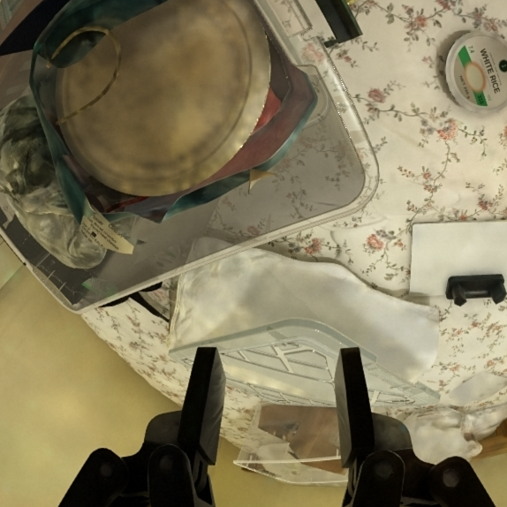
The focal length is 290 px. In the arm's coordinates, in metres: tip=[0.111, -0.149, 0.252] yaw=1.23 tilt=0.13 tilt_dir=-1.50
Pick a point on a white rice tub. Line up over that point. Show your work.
White rice tub: pixel (488, 83)
Spot straight below the gripper: (320, 144)
Error right in the image ≈ 0.233 m
Error up in the image ≈ 0.111 m
Image right, in the arm's axes = (cos(yaw), sin(yaw)) = (cos(1.23), sin(1.23)) = (0.334, 0.942)
Image up, in the arm's axes = (-sin(yaw), cos(yaw)) = (-0.942, 0.334)
Move = error right * image right + error up * image up = 0.233 * (0.334, 0.942) + 0.111 * (-0.942, 0.334) = (-0.027, 0.257) m
Goal = tip + move = (0.111, -0.149) + (-0.027, 0.257) = (0.084, 0.108) m
Distance to move = sqrt((-0.027)^2 + 0.257^2) = 0.258 m
Lined up to begin with (within 0.02 m)? 0.258 >= 0.02, so no
